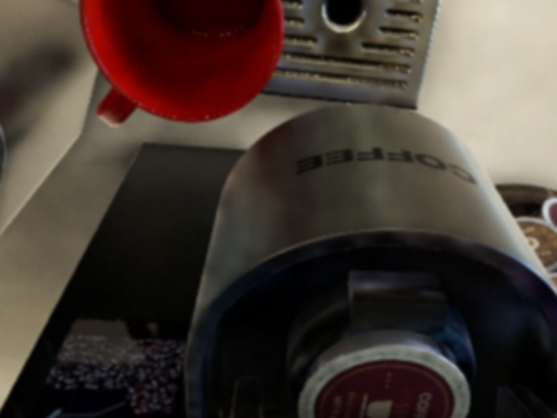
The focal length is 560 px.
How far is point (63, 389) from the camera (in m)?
0.238
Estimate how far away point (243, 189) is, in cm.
19.7
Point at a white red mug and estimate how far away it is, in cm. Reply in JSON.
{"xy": [189, 58], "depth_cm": 32.7}
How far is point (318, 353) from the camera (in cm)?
16.6
